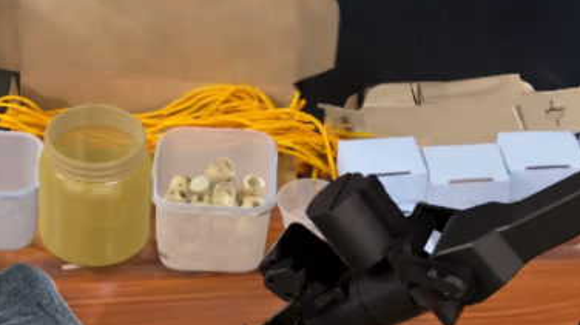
closest between the spot at pixel (472,299) and the spot at pixel (364,14):
the spot at pixel (472,299)
farther-by the spot at pixel (569,130) vs the spot at pixel (387,257):
49cm
estimated depth of the spot at pixel (492,140):
294cm
the spot at pixel (286,120) camera range:
289cm
depth at the spot at pixel (8,316):
271cm
